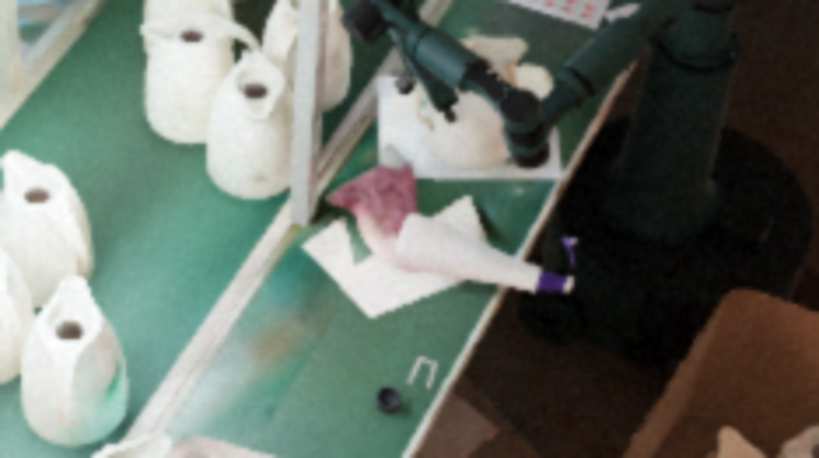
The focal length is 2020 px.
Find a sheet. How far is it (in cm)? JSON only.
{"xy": [376, 284], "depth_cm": 311.9}
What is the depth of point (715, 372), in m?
3.74
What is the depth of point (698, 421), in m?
3.84
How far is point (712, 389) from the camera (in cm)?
378.1
